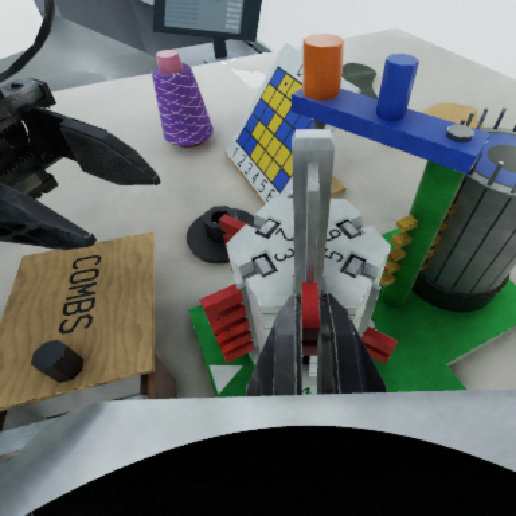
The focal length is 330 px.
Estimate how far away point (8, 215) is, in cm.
12.9
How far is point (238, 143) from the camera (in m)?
0.395
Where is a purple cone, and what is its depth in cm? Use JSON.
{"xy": [191, 126], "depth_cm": 40.1}
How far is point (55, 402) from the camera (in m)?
0.203
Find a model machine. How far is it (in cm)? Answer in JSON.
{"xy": [465, 296], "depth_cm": 23.9}
